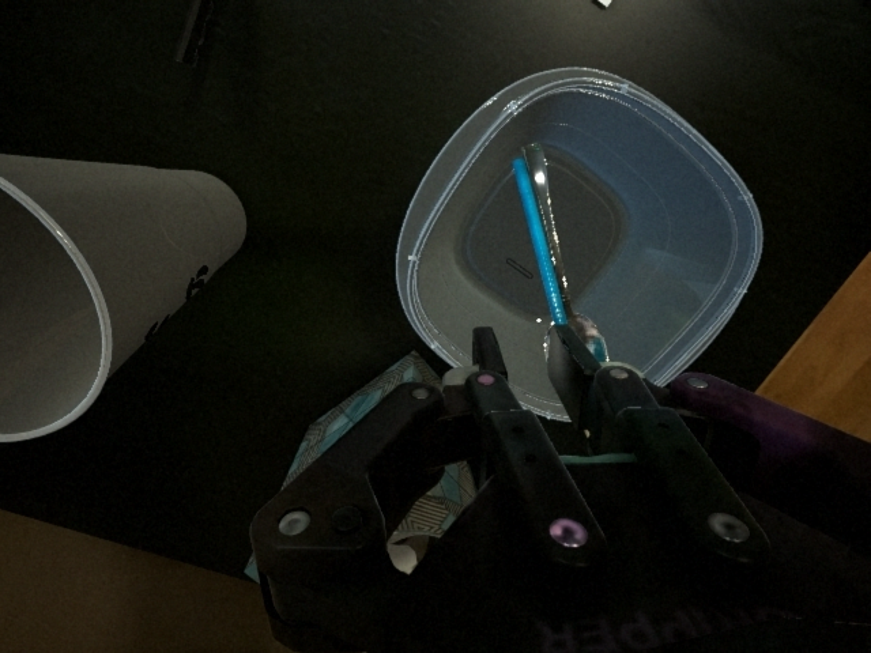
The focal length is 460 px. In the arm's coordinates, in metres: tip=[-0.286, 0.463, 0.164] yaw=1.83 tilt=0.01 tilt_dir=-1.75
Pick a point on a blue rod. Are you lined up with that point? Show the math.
Blue rod: at (536, 234)
Going straight down, the gripper lands at: (478, 257)
Error right in the image ~ 0.030 m
Error up in the image ~ 0.021 m
Image right, in the arm's axes = (cos(yaw), sin(yaw)) = (cos(1.83), sin(1.83)) = (-0.256, 0.967)
Image up, in the arm's axes = (-sin(yaw), cos(yaw)) = (-0.967, -0.256)
Move = error right * image right + error up * image up = 0.030 * (-0.256, 0.967) + 0.021 * (-0.967, -0.256) = (-0.028, 0.024) m
Goal = tip + move = (-0.286, 0.463) + (-0.028, 0.024) = (-0.314, 0.487) m
Length of the move = sqrt((-0.028)**2 + 0.024**2) = 0.037 m
Lined up (within 0.02 m)? 0.037 >= 0.02, so no
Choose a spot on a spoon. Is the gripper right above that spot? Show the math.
Spoon: at (584, 331)
Going straight down, the gripper lands at: (478, 257)
Error right in the image ~ 0.058 m
Error up in the image ~ -0.033 m
Image right, in the arm's axes = (cos(yaw), sin(yaw)) = (cos(1.83), sin(1.83)) = (-0.256, 0.967)
Image up, in the arm's axes = (-sin(yaw), cos(yaw)) = (-0.967, -0.256)
Move = error right * image right + error up * image up = 0.058 * (-0.256, 0.967) + (-0.033) * (-0.967, -0.256) = (0.017, 0.065) m
Goal = tip + move = (-0.286, 0.463) + (0.017, 0.065) = (-0.269, 0.528) m
Length of the move = sqrt(0.017**2 + 0.065**2) = 0.067 m
Lined up (within 0.02 m)? 0.067 >= 0.02, so no
